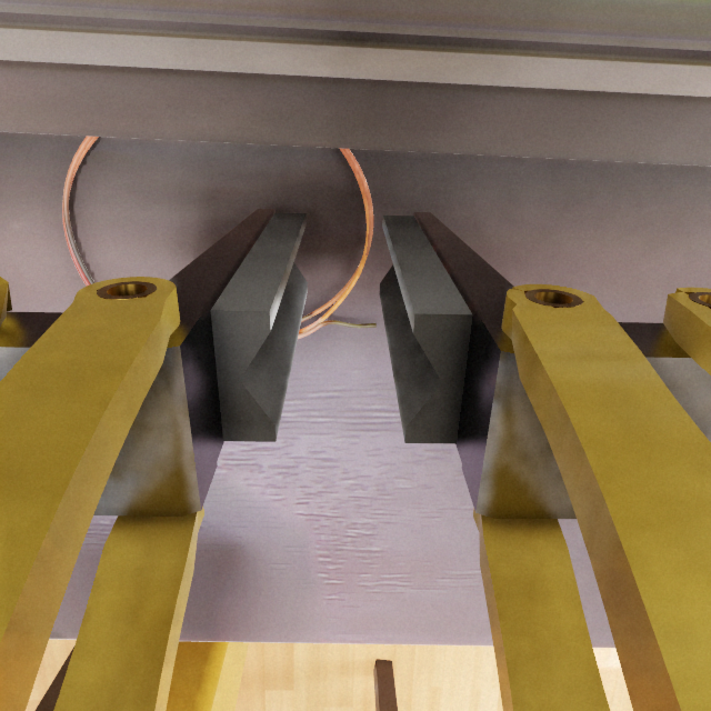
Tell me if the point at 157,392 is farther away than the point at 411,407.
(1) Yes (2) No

(2) No

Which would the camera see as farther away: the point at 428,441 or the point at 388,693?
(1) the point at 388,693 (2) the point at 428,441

(1) the point at 388,693

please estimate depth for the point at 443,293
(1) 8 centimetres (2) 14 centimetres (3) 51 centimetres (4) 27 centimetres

(1) 8 centimetres

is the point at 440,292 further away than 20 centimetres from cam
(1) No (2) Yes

(1) No

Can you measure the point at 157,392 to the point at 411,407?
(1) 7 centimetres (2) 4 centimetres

(2) 4 centimetres

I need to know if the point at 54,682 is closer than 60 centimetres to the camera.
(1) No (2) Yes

(1) No

